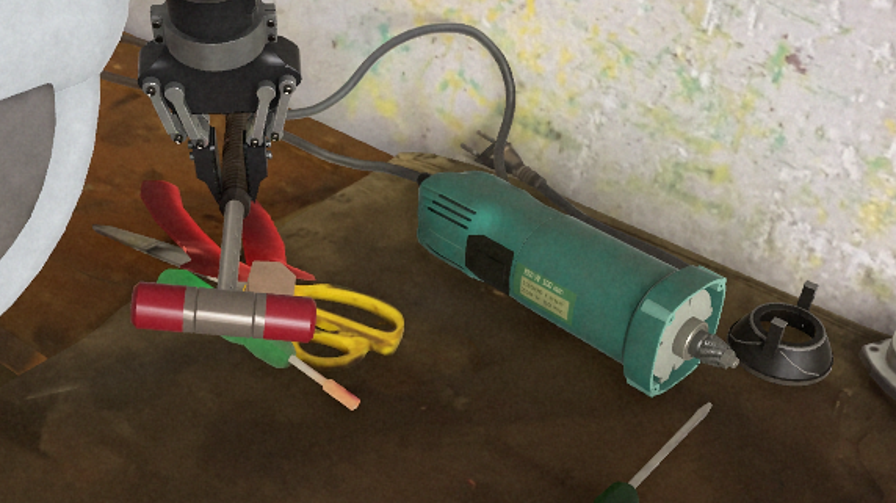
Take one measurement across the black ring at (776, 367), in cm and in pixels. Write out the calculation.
True span ≈ 6.3 cm
Edges: (766, 302), (809, 385)
Span in pixels = √((809 − 766)² + (385 − 302)²) = 93 px
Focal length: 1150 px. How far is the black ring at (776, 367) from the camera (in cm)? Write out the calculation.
Distance = focal length × true span / span in pixels = 1150 × 6.3 / 93 = 77.9 cm
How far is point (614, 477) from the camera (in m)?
0.656
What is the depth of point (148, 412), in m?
0.661
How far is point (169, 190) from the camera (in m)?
0.797
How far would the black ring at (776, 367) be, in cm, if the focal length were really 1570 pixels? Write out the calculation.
Distance = focal length × true span / span in pixels = 1570 × 6.3 / 93 = 106.4 cm
